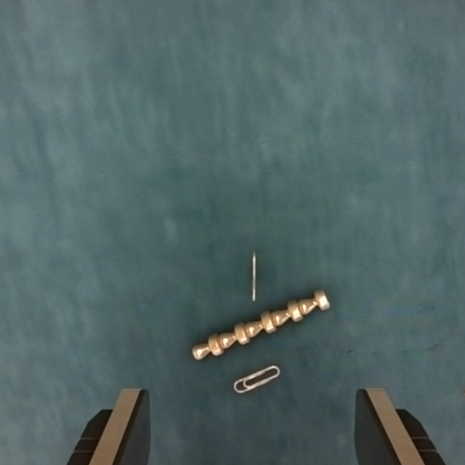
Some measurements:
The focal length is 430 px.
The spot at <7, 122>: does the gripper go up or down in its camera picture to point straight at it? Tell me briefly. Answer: Nudge it up.
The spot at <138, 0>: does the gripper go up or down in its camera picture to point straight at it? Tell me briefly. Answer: Nudge it up.
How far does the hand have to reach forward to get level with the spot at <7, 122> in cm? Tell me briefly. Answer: About 12.0cm.
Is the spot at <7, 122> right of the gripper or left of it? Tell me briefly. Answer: It's left for the spot at <7, 122>.
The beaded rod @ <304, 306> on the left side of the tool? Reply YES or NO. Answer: NO
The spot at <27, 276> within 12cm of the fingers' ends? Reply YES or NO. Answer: NO
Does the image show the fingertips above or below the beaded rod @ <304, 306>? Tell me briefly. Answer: The fingertips appear below the beaded rod @ <304, 306> in the image.
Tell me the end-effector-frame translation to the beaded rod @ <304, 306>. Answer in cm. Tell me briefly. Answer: Move the gripper 3.1cm right, 1.6cm down and 10.8cm forward.
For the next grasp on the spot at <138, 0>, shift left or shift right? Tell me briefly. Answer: Easy: left.
